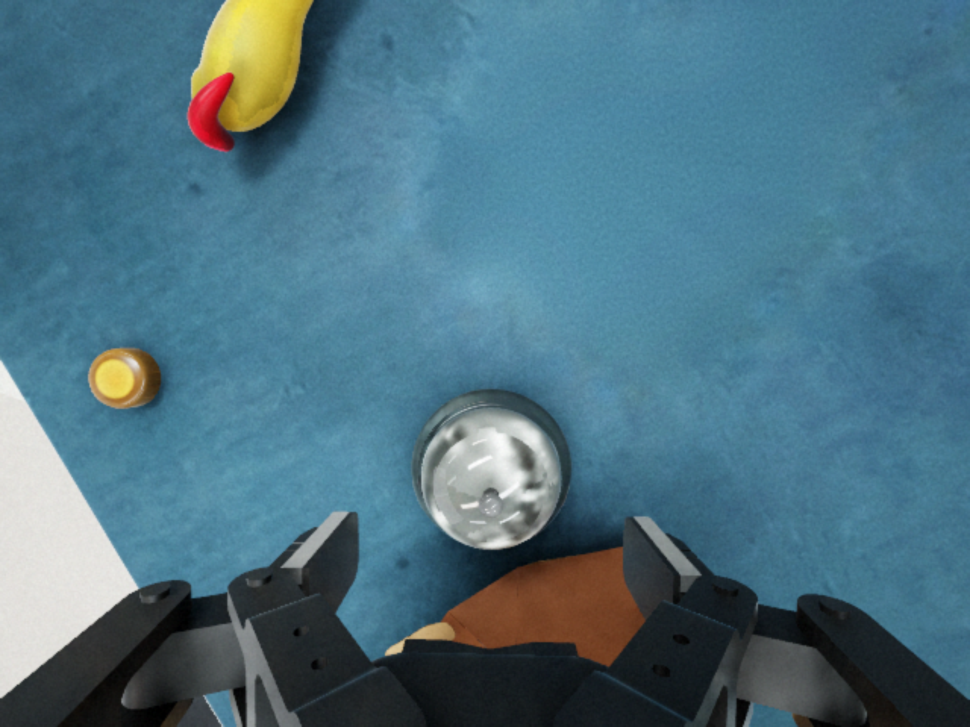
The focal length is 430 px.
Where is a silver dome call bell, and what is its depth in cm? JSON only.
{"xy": [476, 477], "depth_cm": 18.0}
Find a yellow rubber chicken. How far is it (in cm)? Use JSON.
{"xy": [231, 71], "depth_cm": 18.0}
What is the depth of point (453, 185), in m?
0.213
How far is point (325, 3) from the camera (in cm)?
21.0
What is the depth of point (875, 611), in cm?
22.0
